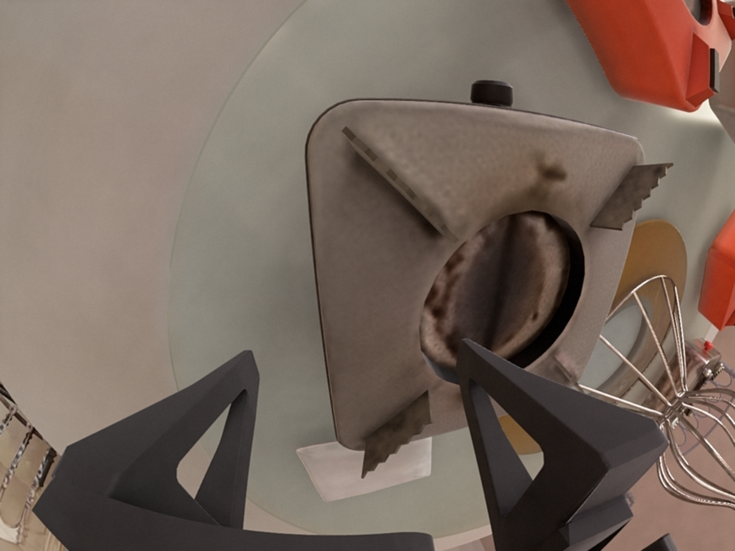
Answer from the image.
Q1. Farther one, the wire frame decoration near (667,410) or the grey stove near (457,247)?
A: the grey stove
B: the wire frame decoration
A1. B

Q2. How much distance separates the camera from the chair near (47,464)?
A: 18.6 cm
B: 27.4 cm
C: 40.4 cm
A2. C

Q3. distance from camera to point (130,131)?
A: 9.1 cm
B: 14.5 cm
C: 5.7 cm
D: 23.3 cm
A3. B

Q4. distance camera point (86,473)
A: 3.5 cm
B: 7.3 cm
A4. A

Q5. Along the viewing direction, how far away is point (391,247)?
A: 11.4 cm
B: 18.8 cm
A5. A

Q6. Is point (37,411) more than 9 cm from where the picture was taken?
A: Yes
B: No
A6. A

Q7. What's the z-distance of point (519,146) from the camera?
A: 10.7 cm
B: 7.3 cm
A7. A

